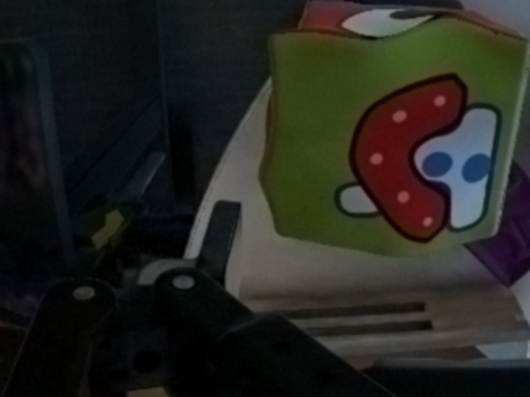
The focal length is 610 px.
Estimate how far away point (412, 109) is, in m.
0.191
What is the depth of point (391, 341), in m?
0.360
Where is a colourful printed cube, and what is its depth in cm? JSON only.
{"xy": [382, 98], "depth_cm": 18.9}
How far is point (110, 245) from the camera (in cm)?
48.7
